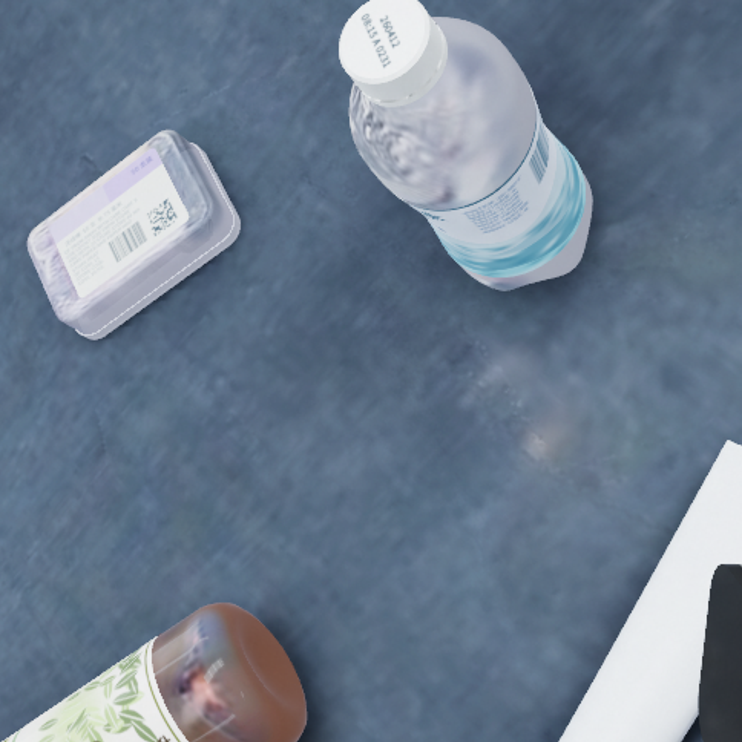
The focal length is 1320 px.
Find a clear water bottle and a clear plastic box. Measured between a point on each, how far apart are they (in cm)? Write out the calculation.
Clear water bottle: at (445, 164), depth ≈ 43.1 cm
Clear plastic box: at (137, 204), depth ≈ 61.2 cm
Difference in the image plane ≈ 12.4 cm
Depth difference = 61.2 - 43.1 = 18.1 cm
Distance = √(difference in the image plane² + depth difference²) = √(12.4² + 18.1²) = 21.9 cm
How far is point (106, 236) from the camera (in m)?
0.615
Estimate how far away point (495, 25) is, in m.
0.580
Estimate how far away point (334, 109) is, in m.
0.607
